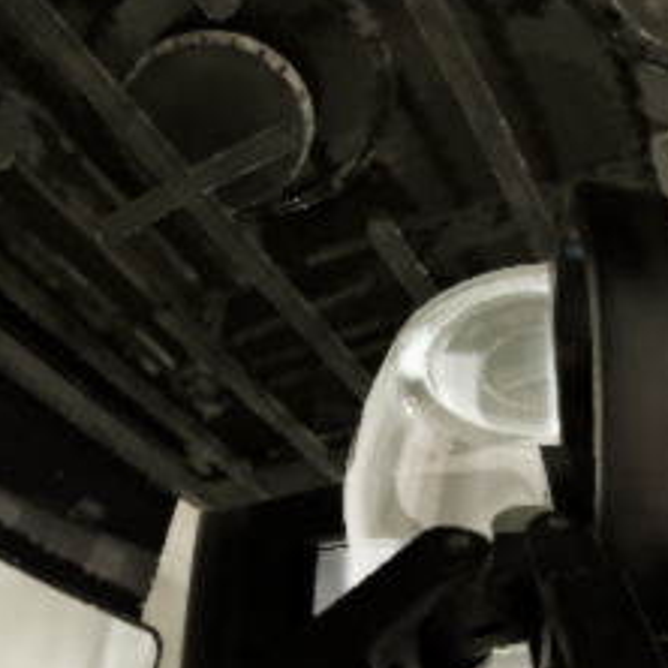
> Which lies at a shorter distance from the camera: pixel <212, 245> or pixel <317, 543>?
pixel <212, 245>
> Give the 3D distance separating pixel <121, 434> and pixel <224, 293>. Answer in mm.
94
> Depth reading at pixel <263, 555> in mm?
421
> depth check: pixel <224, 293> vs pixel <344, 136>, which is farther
pixel <224, 293>
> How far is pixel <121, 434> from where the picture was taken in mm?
372
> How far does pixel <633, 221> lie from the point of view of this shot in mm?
131
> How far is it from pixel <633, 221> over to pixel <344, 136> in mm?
175
